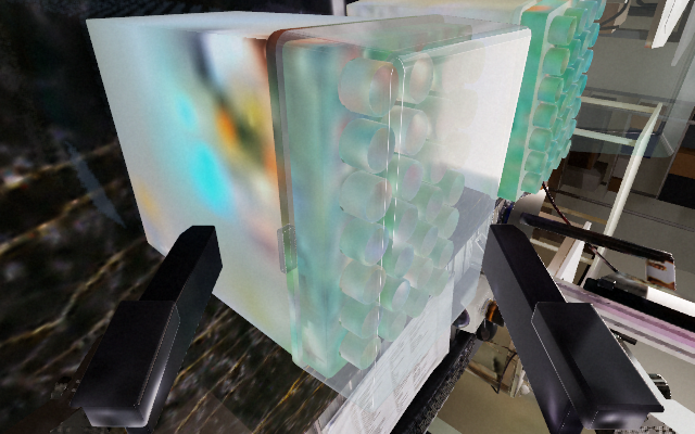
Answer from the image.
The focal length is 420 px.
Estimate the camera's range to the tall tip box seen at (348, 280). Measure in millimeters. It's roughly 125 millimeters from the lens.
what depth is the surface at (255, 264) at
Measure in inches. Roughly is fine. Roughly 6 inches.
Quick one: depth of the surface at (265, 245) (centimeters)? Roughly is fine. I'd say 15 centimeters.
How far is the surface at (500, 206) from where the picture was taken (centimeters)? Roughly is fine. It's about 76 centimeters away.
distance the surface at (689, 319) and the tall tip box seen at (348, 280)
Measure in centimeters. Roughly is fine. Best guess: 52 centimeters.
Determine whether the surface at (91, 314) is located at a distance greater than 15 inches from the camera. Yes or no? no
